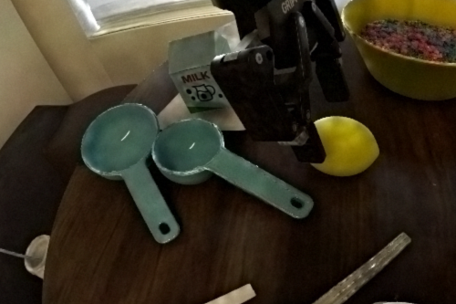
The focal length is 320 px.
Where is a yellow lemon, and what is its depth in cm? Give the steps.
Location: (340, 141)
Opposite edges: (344, 176), (347, 117)
Size in the image = √((347 − 344)² + (176 − 117)²) = 59 px
True size ≈ 4.3 cm
Distance = focal length × true size / size in the image = 320 × 4.3 / 59 = 23.3 cm
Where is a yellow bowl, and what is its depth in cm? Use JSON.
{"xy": [434, 79], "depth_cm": 24.3}
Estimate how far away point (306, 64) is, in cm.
18.4
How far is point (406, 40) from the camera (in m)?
0.304
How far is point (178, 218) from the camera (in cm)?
26.1
